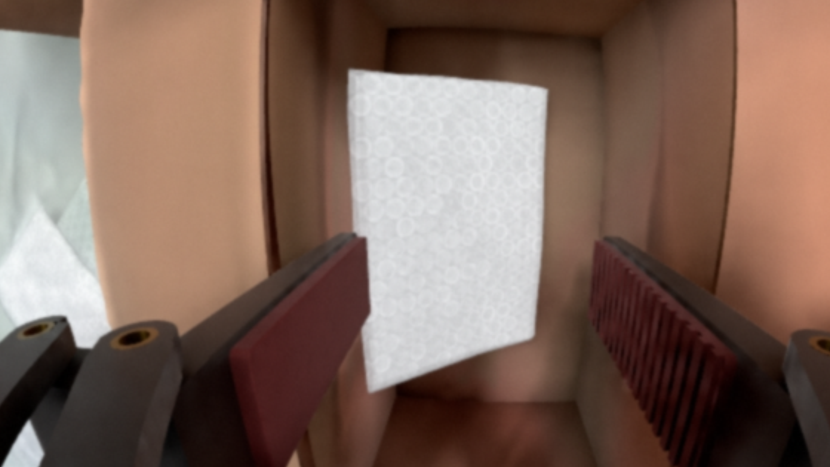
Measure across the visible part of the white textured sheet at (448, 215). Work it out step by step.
True size ≈ 12.8 cm
Edges: (448, 77), (448, 364)
Apparent size = 364 − 77 = 287 px
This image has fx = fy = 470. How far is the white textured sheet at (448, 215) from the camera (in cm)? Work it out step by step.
Distance from the camera = focal length × true size / apparent size = 470 × 12.8 / 287 = 21.0 cm
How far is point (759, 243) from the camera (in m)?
0.09
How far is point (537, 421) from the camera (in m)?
0.24
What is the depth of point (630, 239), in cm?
17.7
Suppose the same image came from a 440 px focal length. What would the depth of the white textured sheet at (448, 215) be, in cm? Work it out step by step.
Distance from the camera = focal length × true size / apparent size = 440 × 12.8 / 287 = 19.6 cm
